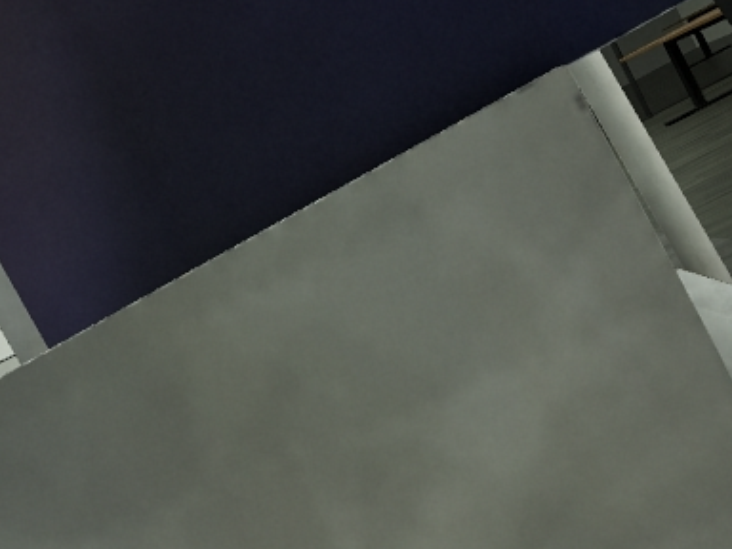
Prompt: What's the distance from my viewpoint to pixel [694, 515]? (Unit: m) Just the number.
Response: 0.061

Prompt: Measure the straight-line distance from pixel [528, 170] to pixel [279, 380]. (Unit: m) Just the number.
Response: 0.034

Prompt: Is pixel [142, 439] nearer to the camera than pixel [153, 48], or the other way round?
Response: pixel [142, 439]

